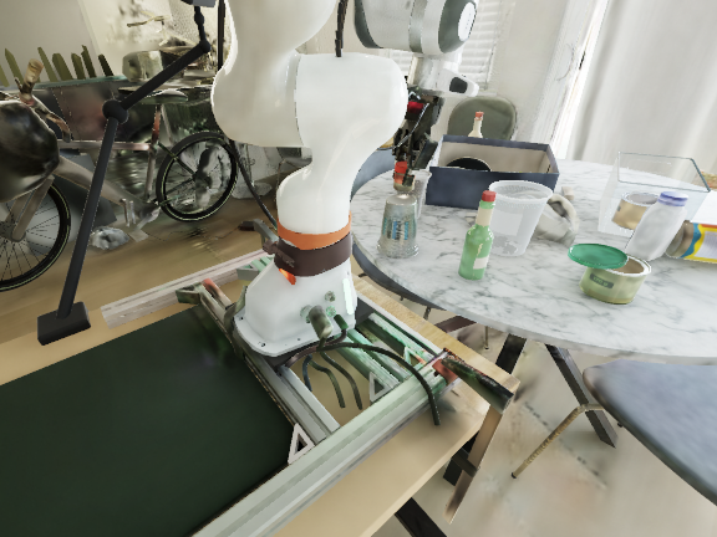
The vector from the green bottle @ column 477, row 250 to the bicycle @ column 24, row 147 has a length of 1.835 m.
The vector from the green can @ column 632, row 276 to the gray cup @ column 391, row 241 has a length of 0.414 m.
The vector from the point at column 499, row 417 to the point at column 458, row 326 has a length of 0.795 m.
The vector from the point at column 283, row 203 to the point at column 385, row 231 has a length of 0.335 m.
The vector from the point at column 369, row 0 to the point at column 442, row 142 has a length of 0.693 m.
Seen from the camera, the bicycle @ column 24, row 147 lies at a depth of 1.313 m.
